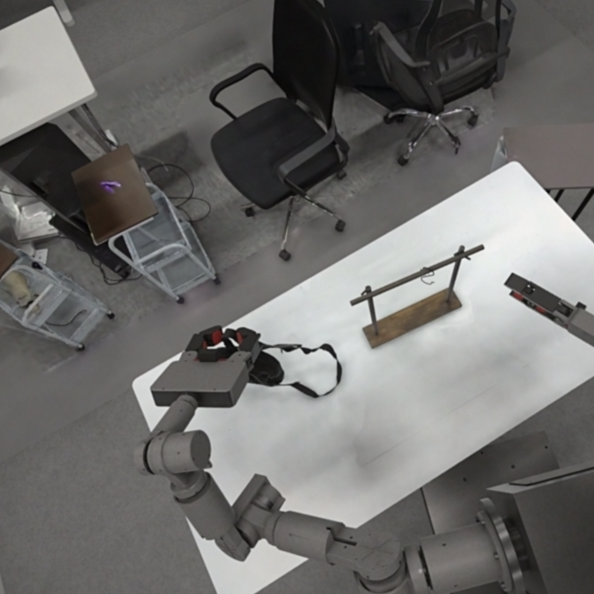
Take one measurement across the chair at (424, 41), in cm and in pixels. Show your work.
Actual size ≈ 66.0 cm
Opposite edges: (370, 30), (506, 58)
Size in the image = sqrt((506 - 370)^2 + (58 - 30)^2) = 139 px
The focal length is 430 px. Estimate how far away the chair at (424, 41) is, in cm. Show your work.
Distance = focal length * actual size / size in the image = 430 * 66.0 / 139 = 204.2 cm
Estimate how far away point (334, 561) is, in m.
0.77
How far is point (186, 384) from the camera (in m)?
0.90
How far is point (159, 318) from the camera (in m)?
2.43
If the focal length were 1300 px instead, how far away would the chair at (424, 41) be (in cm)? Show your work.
Distance = focal length * actual size / size in the image = 1300 * 66.0 / 139 = 617.3 cm
